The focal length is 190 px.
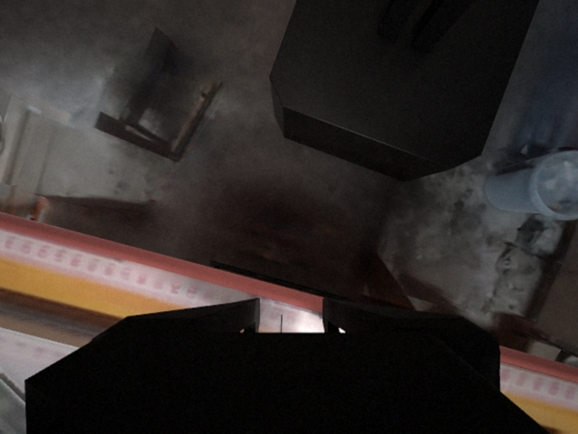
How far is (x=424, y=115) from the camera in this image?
505 millimetres

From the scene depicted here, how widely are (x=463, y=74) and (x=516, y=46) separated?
0.517 feet

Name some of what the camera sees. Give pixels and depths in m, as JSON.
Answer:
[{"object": "pale blue bucket", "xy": [554, 193], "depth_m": 0.631}]

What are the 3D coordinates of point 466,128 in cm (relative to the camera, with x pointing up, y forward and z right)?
(23.5, 50.7, 47.4)

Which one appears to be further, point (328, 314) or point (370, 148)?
point (370, 148)

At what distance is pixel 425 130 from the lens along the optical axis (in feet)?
1.660

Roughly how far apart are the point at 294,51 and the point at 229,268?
0.722 metres

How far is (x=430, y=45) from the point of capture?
483 mm

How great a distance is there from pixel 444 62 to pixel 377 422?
76.3 cm

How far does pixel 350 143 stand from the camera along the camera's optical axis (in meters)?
0.569

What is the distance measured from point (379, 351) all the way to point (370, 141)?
576 millimetres

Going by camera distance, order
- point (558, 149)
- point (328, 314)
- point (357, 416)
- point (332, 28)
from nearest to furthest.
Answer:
point (357, 416) < point (328, 314) < point (332, 28) < point (558, 149)

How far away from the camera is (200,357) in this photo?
0.033 metres

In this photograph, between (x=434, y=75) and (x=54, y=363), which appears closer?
(x=54, y=363)

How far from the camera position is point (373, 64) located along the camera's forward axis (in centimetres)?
50.2

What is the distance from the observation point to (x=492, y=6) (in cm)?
50.2

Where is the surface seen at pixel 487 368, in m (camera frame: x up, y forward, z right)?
(-0.031, 0.039, 0.040)

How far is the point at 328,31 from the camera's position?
0.500m
